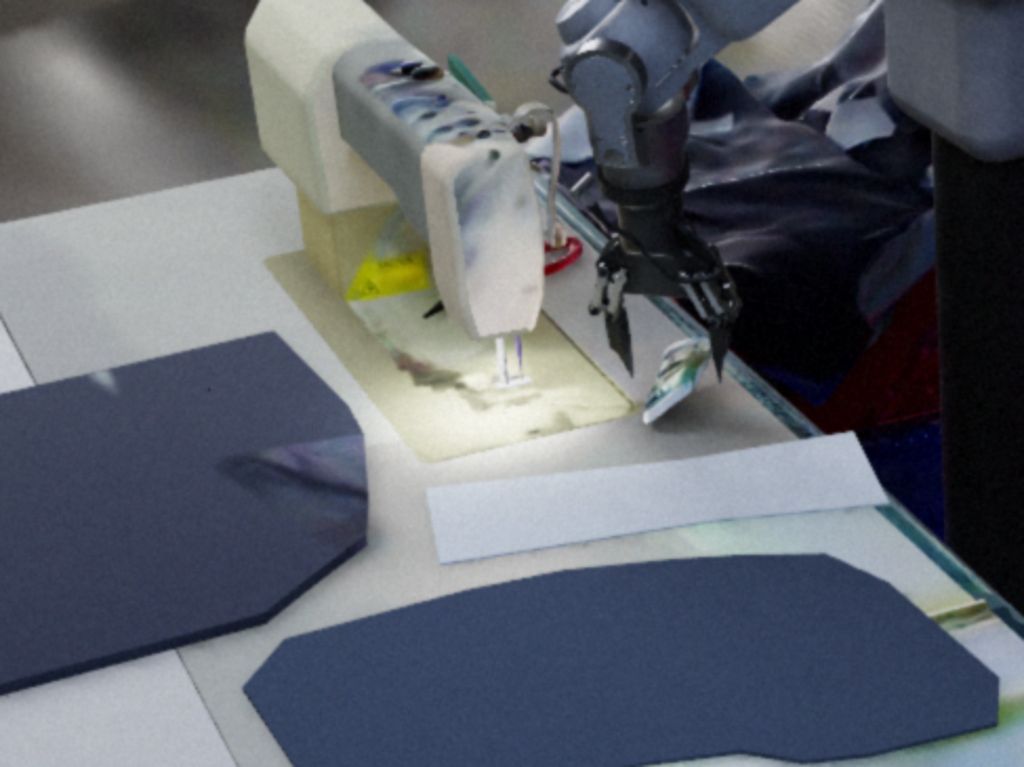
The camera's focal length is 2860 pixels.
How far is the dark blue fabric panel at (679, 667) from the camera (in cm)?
189.4
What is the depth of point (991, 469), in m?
2.628
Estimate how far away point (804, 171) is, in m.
2.928
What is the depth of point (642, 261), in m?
2.171
